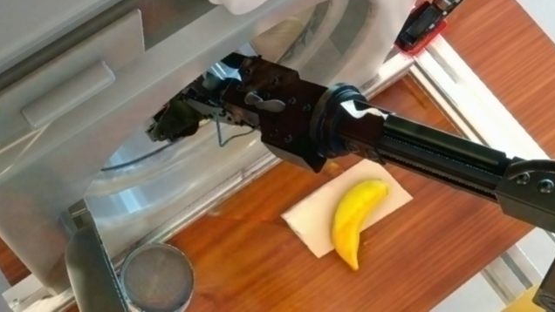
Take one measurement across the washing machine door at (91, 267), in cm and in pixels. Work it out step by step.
True size ≈ 2.8 cm
Endpoints: (69, 277), (110, 260)
Apparent size = √((110 - 69)² + (277 - 260)²) = 44 px
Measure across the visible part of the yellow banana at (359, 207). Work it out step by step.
True size ≈ 8.0 cm
Endpoints: (340, 256), (371, 180)
Apparent size = √((371 - 340)² + (256 - 180)²) = 82 px
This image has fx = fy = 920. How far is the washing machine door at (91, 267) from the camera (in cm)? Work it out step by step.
Distance from the camera = focal length · true size / apparent size = 920 · 2.8 / 44 = 58.5 cm
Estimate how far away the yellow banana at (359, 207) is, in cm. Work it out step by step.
Distance from the camera = focal length · true size / apparent size = 920 · 8.0 / 82 = 89.8 cm
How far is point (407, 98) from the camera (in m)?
0.95
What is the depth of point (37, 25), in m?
0.42
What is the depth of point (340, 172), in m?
0.92
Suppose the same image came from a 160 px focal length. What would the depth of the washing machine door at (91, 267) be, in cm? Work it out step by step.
Distance from the camera = focal length · true size / apparent size = 160 · 2.8 / 44 = 10.2 cm
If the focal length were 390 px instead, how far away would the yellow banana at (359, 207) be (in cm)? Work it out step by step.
Distance from the camera = focal length · true size / apparent size = 390 · 8.0 / 82 = 38.0 cm
